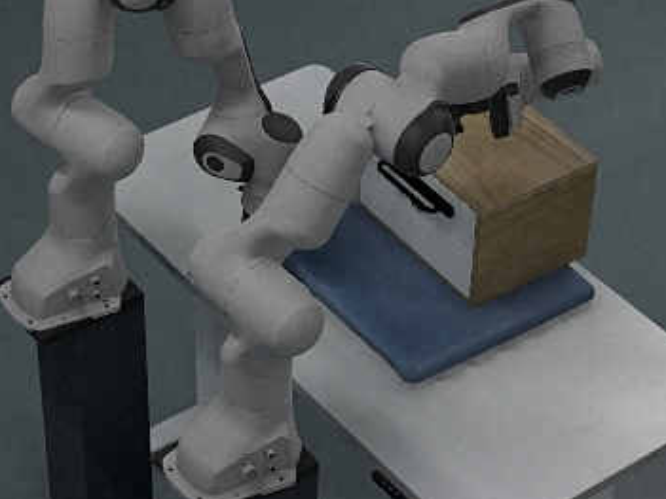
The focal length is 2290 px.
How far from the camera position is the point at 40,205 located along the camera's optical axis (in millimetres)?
5260

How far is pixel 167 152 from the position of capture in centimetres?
423.6

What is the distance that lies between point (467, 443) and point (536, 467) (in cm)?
11.9

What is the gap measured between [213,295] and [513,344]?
2.171 ft

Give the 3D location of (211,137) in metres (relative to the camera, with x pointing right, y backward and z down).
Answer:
(-0.198, -3.740, -0.183)

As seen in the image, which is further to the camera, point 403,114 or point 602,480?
point 602,480

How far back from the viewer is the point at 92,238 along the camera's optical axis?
3.81 m

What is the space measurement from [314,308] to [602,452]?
2.000 ft

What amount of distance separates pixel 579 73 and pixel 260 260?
2.054 ft

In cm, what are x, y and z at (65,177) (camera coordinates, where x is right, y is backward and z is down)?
(-44.0, -376.2, -11.8)

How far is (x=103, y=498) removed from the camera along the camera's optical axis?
13.697 feet

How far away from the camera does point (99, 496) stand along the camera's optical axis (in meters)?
4.17

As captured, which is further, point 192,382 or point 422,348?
point 192,382

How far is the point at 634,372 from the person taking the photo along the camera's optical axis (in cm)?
380.9

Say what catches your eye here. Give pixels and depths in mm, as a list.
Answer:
- blue cushion (388, 272): 3930 mm

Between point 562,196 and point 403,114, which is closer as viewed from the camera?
point 403,114

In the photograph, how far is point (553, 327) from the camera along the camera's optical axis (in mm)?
3891

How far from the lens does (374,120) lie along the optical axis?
3370 mm
